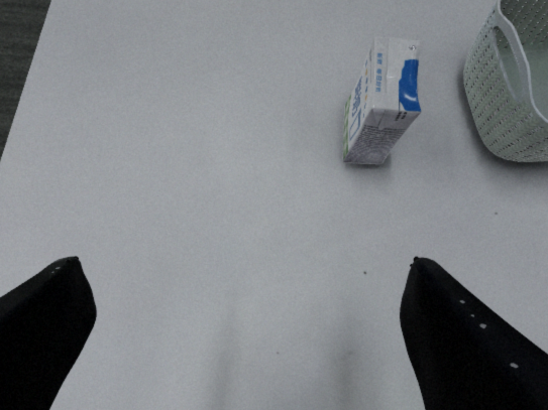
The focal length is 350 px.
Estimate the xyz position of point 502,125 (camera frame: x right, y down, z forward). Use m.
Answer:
(0.202, -0.070, 0.311)

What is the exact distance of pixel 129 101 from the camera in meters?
0.379

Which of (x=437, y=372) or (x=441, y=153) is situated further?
(x=441, y=153)

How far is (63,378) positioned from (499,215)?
1.239ft

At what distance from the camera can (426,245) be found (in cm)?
33.7

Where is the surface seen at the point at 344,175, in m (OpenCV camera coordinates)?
(0.072, -0.029, 0.356)

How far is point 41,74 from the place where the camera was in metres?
0.388

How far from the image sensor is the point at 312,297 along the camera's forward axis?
32.5 centimetres

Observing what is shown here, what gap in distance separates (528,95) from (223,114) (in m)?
0.270

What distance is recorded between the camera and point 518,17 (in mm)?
345

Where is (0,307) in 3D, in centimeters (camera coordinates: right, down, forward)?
(-5.7, 2.2, 7.4)

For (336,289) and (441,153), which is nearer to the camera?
(336,289)

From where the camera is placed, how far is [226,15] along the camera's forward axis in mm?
407

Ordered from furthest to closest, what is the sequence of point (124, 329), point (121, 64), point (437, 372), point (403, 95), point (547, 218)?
point (121, 64)
point (547, 218)
point (124, 329)
point (403, 95)
point (437, 372)

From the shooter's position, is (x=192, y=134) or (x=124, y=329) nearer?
(x=124, y=329)

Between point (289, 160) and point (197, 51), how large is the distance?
0.533 feet

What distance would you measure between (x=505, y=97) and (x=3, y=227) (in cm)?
47.3

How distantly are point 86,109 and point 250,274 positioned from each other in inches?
9.68

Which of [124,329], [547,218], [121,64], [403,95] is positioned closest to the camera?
[403,95]

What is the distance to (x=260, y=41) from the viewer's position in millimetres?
398

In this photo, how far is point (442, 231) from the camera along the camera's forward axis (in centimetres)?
34.0

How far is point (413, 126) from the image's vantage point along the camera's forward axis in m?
0.370

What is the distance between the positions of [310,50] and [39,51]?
0.973ft
